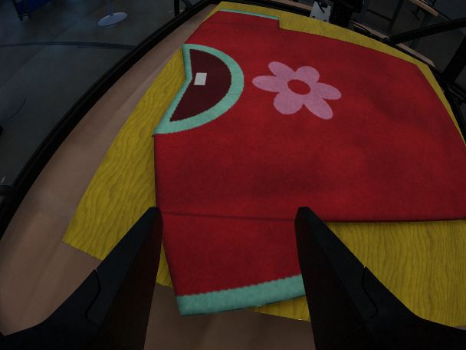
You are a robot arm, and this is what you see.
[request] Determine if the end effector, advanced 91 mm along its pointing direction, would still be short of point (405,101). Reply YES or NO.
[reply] YES
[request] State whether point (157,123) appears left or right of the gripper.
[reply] left
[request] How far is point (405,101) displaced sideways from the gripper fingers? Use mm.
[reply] 251 mm right
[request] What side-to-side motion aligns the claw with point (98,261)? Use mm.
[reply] 139 mm left
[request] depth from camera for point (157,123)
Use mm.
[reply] about 221 mm
